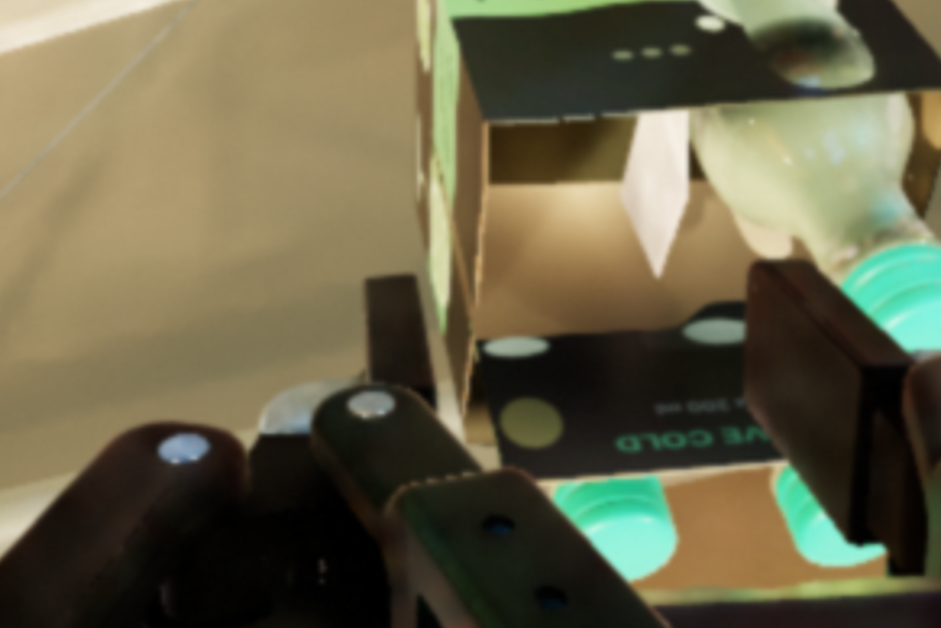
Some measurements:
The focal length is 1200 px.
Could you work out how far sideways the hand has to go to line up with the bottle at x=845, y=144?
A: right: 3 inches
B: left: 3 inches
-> A: right: 3 inches
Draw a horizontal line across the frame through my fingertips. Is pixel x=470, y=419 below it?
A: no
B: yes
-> B: yes
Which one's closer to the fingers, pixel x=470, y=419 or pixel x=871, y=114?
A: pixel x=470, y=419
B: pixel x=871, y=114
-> B: pixel x=871, y=114
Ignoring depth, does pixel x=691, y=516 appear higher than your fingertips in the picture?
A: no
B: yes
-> A: no
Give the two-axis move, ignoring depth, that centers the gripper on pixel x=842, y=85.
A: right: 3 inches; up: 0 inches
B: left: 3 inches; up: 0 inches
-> A: right: 3 inches; up: 0 inches
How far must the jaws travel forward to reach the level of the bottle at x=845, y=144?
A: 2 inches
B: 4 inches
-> B: 4 inches
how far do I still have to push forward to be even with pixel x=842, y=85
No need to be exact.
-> 4 inches
